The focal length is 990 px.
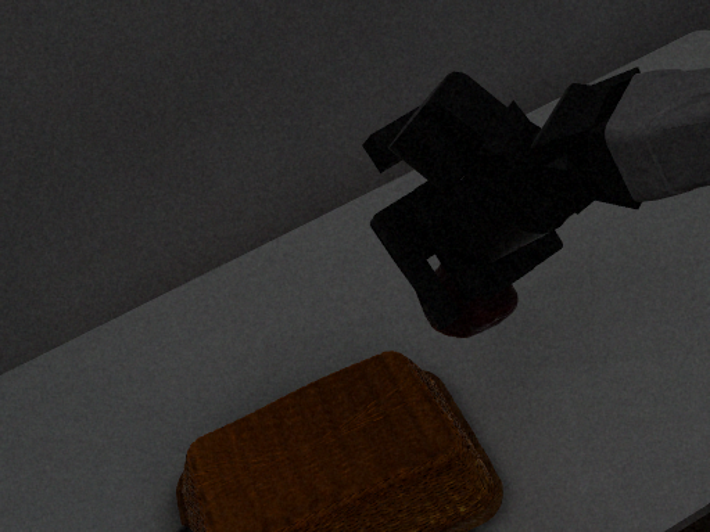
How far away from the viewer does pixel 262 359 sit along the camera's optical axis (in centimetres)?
110.3

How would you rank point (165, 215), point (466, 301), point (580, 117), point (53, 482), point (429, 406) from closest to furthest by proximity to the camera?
point (580, 117), point (466, 301), point (429, 406), point (53, 482), point (165, 215)

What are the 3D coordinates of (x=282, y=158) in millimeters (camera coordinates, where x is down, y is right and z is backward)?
(-132, -90, -1216)

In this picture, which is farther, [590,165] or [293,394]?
[293,394]

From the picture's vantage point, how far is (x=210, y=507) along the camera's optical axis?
85.8cm

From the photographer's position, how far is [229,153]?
1175 mm

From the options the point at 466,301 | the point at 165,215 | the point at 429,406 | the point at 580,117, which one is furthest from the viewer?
the point at 165,215

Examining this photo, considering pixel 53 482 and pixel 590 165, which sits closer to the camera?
pixel 590 165

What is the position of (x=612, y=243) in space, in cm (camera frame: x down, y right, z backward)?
(-2.6, 29.3, -112.4)

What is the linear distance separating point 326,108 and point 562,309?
1.239 feet

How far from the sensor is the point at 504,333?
106.2 cm

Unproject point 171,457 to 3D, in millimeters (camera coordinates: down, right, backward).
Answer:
(201, -192, -1031)

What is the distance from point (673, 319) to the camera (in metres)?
1.030

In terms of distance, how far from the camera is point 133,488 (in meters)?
1.012

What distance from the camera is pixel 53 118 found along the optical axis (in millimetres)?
1047

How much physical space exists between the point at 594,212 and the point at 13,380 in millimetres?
711

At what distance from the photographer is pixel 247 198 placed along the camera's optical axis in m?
1.226

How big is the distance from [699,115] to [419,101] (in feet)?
2.485

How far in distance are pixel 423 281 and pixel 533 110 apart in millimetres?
684

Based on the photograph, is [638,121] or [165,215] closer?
[638,121]

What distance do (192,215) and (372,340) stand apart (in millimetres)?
283

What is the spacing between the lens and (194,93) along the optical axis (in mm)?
1108

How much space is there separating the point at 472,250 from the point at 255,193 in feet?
1.839
